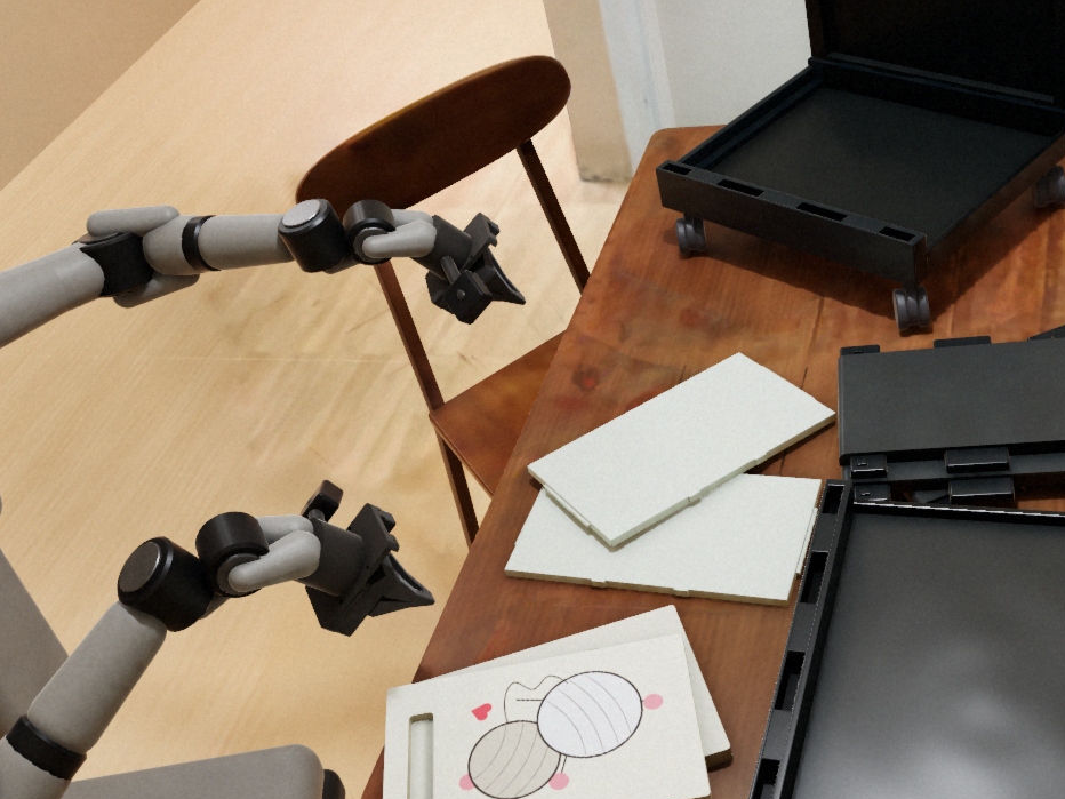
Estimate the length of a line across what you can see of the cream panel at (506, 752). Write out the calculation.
Real span ~ 27.4 cm
Edges: (384, 774), (698, 719)
Span in pixels = sqrt((698 - 384)**2 + (774 - 719)**2) = 319 px
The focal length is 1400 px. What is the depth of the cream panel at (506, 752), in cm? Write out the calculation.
Depth = focal length * real span / span in pixels = 1400 * 27.4 / 319 = 120.3 cm
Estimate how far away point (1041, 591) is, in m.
1.211
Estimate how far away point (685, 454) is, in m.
1.460
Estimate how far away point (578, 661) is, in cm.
125.8
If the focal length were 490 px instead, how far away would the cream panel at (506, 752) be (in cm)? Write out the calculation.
Depth = focal length * real span / span in pixels = 490 * 27.4 / 319 = 42.1 cm
